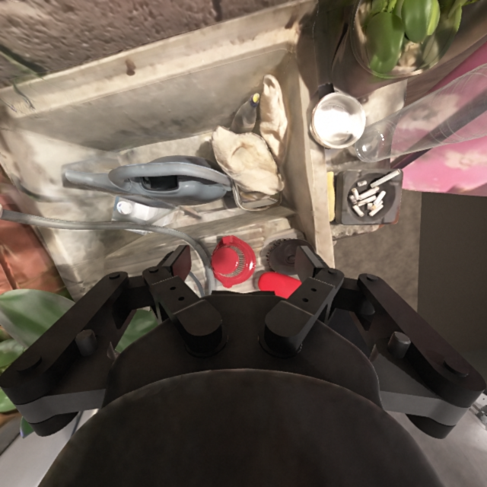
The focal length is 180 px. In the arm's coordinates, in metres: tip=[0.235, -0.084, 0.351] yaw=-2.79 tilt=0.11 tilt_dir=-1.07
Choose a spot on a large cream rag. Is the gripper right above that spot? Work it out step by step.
Large cream rag: at (251, 171)
Spot straight below the gripper: (245, 207)
Gap right in the picture ≈ 0.011 m
Gap up in the picture ≈ 0.091 m
Picture right, in the arm's axes = (cos(yaw), sin(yaw)) = (cos(-2.79), sin(-2.79)) = (-0.939, -0.344)
Picture up, in the arm's axes = (-sin(yaw), cos(yaw)) = (0.344, -0.939)
Move = gap right × picture right + gap up × picture up = 0.011 × (-0.939, -0.344) + 0.091 × (0.344, -0.939) = (0.021, -0.089) m
Goal = tip + move = (0.235, -0.084) + (0.021, -0.089) = (0.256, -0.173) m
Length of the move = √(0.021² + (-0.089)²) = 0.091 m
Lined up (within 0.02 m)? 0.091 ≥ 0.02, so no
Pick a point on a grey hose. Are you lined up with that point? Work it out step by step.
Grey hose: at (98, 225)
Spot straight below the gripper: (245, 207)
Gap right in the picture ≈ -0.266 m
Gap up in the picture ≈ -0.013 m
Picture right, in the arm's axes = (cos(yaw), sin(yaw)) = (cos(-2.79), sin(-2.79)) = (-0.939, -0.344)
Picture up, in the arm's axes = (-sin(yaw), cos(yaw)) = (0.344, -0.939)
Move = gap right × picture right + gap up × picture up = -0.266 × (-0.939, -0.344) + (-0.013) × (0.344, -0.939) = (0.245, 0.104) m
Goal = tip + move = (0.235, -0.084) + (0.245, 0.104) = (0.480, 0.020) m
Length of the move = √(0.245² + 0.104²) = 0.266 m
Lined up (within 0.02 m)? 0.266 ≥ 0.02, so no
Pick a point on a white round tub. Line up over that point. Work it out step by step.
White round tub: at (339, 124)
Spot straight below the gripper: (245, 207)
Gap right in the picture ≈ 0.145 m
Gap up in the picture ≈ 0.152 m
Picture right, in the arm's axes = (cos(yaw), sin(yaw)) = (cos(-2.79), sin(-2.79)) = (-0.939, -0.344)
Picture up, in the arm's axes = (-sin(yaw), cos(yaw)) = (0.344, -0.939)
Move = gap right × picture right + gap up × picture up = 0.145 × (-0.939, -0.344) + 0.152 × (0.344, -0.939) = (-0.084, -0.193) m
Goal = tip + move = (0.235, -0.084) + (-0.084, -0.193) = (0.151, -0.277) m
Length of the move = √((-0.084)² + (-0.193)²) = 0.210 m
Lined up already (within 0.02 m)? 0.210 ≥ 0.02, so no
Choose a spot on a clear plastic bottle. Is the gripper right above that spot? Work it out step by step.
Clear plastic bottle: at (405, 126)
Spot straight below the gripper: (245, 207)
Gap right in the picture ≈ 0.181 m
Gap up in the picture ≈ 0.123 m
Picture right, in the arm's axes = (cos(yaw), sin(yaw)) = (cos(-2.79), sin(-2.79)) = (-0.939, -0.344)
Picture up, in the arm's axes = (-sin(yaw), cos(yaw)) = (0.344, -0.939)
Move = gap right × picture right + gap up × picture up = 0.181 × (-0.939, -0.344) + 0.123 × (0.344, -0.939) = (-0.128, -0.178) m
Goal = tip + move = (0.235, -0.084) + (-0.128, -0.178) = (0.107, -0.262) m
Length of the move = √((-0.128)² + (-0.178)²) = 0.219 m
Lined up (within 0.02 m)? 0.219 ≥ 0.02, so no
